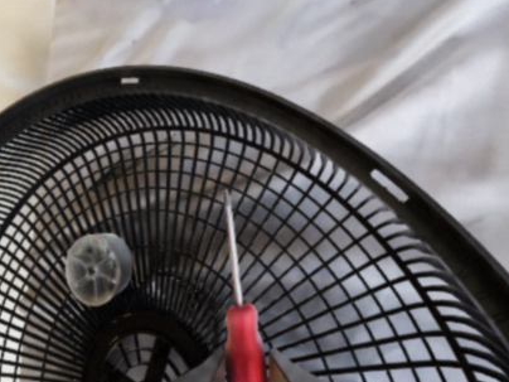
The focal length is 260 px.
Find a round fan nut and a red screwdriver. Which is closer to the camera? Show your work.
Round fan nut: pixel (88, 274), depth ~ 19.8 cm
Red screwdriver: pixel (245, 363), depth ~ 13.4 cm
Depths: 13.4 < 19.8
Closer: red screwdriver
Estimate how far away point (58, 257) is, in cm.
23.1
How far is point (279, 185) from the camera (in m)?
0.191
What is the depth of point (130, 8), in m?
0.271
